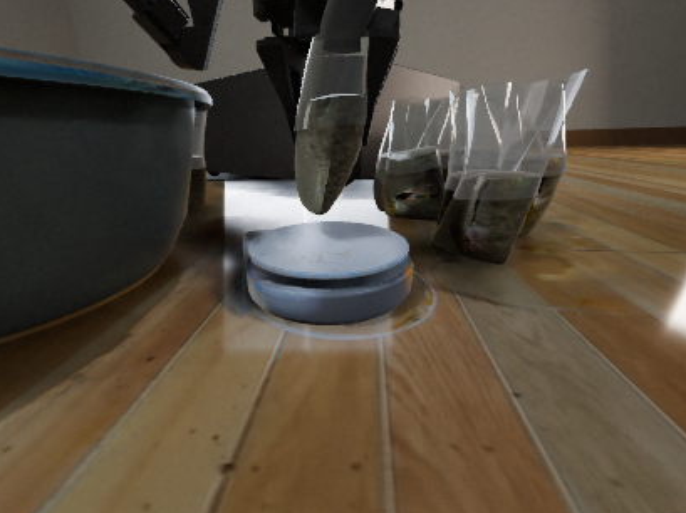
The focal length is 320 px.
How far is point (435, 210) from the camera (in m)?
0.470
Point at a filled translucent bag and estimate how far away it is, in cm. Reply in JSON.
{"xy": [339, 52], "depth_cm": 21.0}
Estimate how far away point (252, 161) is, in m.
0.713
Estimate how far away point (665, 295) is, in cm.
25.4
